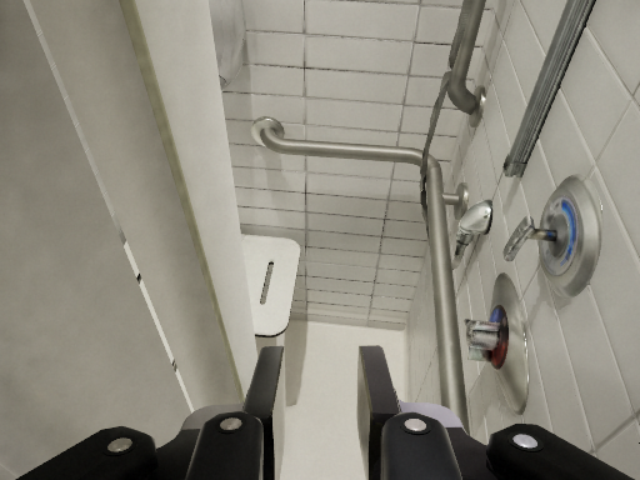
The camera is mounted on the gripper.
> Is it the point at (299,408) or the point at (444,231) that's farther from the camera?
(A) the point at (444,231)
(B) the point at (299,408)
(B) the point at (299,408)
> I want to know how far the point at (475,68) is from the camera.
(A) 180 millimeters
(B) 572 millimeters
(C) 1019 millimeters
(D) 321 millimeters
(C) 1019 millimeters
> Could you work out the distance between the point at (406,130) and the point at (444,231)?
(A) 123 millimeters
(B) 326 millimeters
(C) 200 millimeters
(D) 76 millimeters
(B) 326 millimeters
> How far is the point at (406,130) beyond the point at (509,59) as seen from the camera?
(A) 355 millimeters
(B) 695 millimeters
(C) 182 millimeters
(A) 355 millimeters
